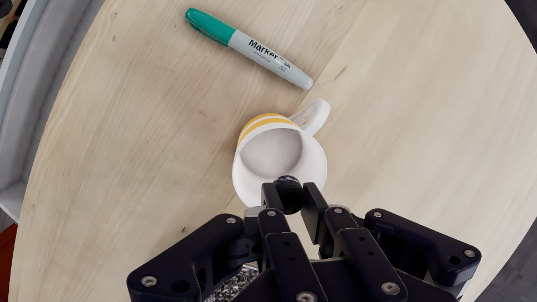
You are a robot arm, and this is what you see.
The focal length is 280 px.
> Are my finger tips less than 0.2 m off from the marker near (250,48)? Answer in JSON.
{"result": true}
